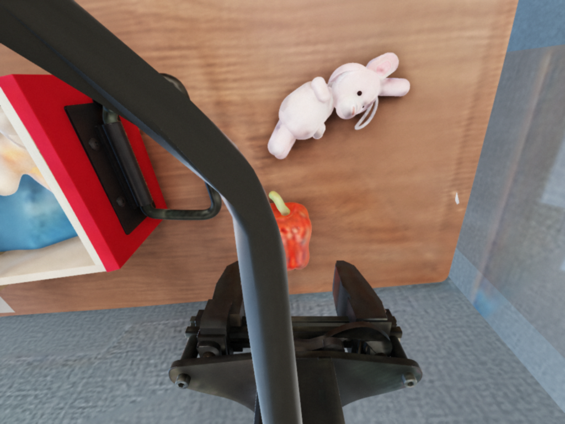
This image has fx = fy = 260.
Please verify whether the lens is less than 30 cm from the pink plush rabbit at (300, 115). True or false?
true
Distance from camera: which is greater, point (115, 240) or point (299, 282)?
point (299, 282)
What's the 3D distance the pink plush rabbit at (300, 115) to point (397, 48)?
approximately 8.8 cm
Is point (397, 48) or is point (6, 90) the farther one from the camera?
point (397, 48)
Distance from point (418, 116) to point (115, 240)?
approximately 24.2 cm
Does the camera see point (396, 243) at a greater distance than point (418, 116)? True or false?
true
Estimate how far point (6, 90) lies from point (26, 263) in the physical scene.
approximately 12.4 cm
